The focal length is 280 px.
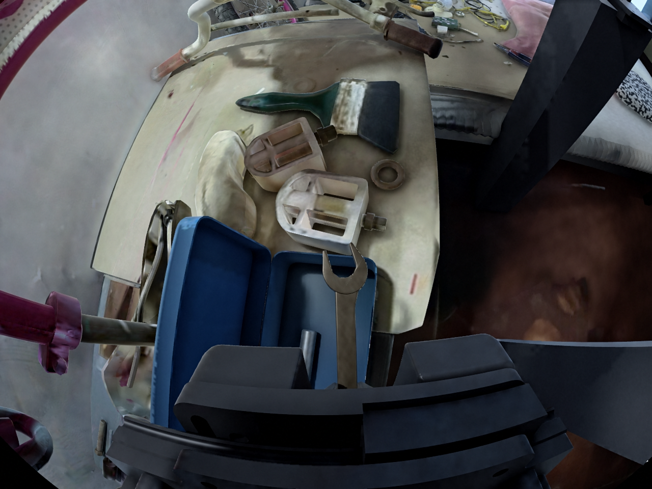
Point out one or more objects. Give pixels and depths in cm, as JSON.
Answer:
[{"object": "brown ring", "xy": [402, 171], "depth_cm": 27.7}, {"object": "open end wrench", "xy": [345, 328], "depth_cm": 15.6}, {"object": "green paint brush", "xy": [361, 97], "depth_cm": 30.2}, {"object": "white pedal", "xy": [304, 207], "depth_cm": 25.2}]

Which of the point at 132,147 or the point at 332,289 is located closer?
the point at 332,289

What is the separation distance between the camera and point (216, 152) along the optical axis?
0.279 meters

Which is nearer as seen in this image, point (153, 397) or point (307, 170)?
point (153, 397)

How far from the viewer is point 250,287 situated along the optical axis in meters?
0.233

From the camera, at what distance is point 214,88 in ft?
1.252

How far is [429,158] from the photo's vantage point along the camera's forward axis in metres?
0.283

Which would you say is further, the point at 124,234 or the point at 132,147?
the point at 132,147

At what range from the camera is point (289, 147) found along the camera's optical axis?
0.901 feet

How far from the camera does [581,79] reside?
30.9 cm

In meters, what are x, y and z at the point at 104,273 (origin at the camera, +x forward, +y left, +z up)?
(0.329, 0.331, -0.044)

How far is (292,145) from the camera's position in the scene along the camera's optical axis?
0.902 ft

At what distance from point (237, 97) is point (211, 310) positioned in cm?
32.1

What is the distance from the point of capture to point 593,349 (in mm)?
260

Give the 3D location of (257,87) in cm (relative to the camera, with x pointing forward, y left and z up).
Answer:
(36.2, 10.1, 23.1)

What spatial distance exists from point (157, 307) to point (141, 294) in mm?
29

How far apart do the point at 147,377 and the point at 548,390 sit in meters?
0.615

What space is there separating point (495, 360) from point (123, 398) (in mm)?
317
